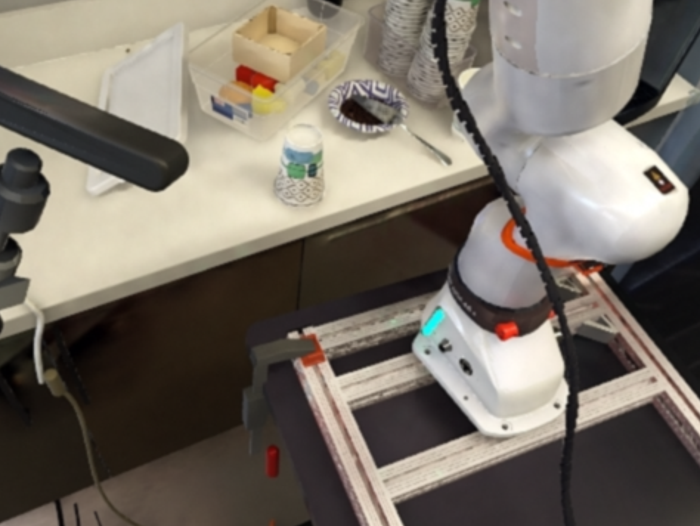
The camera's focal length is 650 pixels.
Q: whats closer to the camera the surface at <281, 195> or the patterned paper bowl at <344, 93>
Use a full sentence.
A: Comparing how far the surface at <281, 195> and the patterned paper bowl at <344, 93> are from the camera, the nearer is the surface at <281, 195>.
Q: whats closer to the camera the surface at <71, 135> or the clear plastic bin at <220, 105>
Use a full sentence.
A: Comparing how far the surface at <71, 135> and the clear plastic bin at <220, 105> are from the camera, the nearer is the surface at <71, 135>.
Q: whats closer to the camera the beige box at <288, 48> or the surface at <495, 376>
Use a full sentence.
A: Comparing how far the beige box at <288, 48> and the surface at <495, 376> are from the camera, the nearer is the surface at <495, 376>.
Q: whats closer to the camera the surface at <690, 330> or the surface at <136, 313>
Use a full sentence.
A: Comparing how far the surface at <690, 330> and the surface at <136, 313> are from the camera, the nearer is the surface at <136, 313>.
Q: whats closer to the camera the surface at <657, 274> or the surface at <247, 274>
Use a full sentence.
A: Comparing how far the surface at <657, 274> and the surface at <247, 274> are from the camera, the nearer is the surface at <247, 274>.
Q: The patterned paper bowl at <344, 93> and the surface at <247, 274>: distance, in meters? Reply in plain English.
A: Straight-line distance, the patterned paper bowl at <344, 93> to the surface at <247, 274>: 0.400m.
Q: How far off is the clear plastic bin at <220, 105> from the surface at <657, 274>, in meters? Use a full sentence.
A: The real-world distance between the surface at <657, 274> and the clear plastic bin at <220, 105> is approximately 1.692m.
